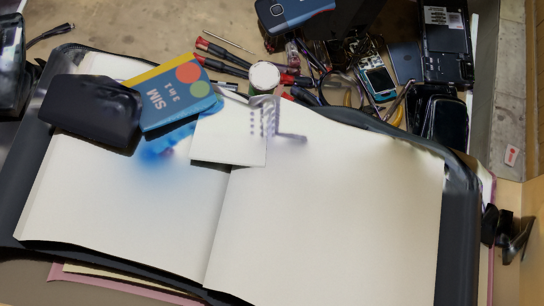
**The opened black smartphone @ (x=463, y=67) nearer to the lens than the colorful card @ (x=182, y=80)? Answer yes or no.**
No

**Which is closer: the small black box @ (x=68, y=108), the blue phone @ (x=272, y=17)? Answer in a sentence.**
The small black box is closer.

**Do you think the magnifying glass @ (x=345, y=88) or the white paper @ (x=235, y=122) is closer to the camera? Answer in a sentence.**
The white paper is closest.

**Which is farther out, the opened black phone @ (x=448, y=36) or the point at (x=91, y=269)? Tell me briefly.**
Looks like the opened black phone @ (x=448, y=36).

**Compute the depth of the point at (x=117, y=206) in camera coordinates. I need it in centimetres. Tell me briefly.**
Close to 40 cm.

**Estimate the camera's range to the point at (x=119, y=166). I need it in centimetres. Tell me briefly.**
41 cm or so.

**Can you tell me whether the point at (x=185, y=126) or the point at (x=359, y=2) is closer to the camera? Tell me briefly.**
The point at (x=185, y=126).

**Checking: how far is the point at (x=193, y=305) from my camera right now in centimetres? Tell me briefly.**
Approximately 43 cm.

